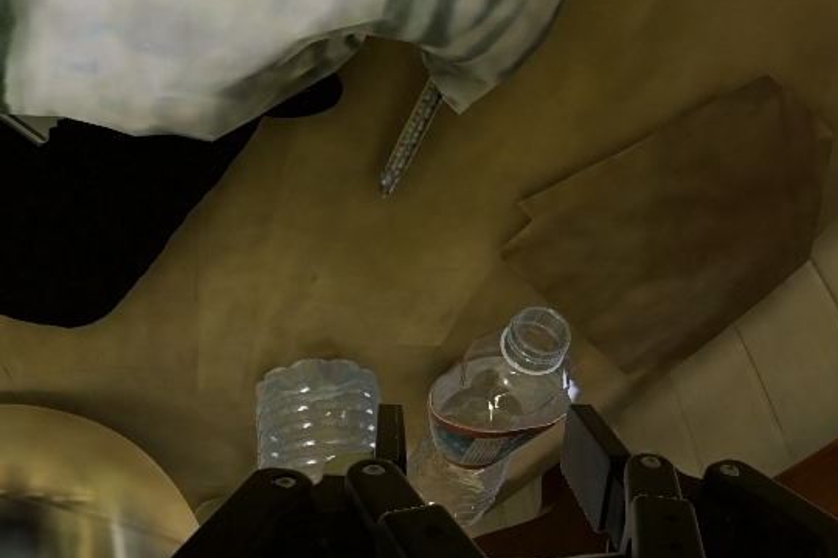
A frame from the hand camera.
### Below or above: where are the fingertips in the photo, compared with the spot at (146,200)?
below

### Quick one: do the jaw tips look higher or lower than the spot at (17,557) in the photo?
higher

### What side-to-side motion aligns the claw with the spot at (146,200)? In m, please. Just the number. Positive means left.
+0.10

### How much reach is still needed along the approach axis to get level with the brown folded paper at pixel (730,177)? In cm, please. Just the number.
6

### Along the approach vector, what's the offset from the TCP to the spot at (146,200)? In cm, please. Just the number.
2

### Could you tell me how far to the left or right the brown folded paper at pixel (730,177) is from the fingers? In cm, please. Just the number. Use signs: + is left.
-11

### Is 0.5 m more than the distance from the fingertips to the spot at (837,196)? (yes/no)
yes

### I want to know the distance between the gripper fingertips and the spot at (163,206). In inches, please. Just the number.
5

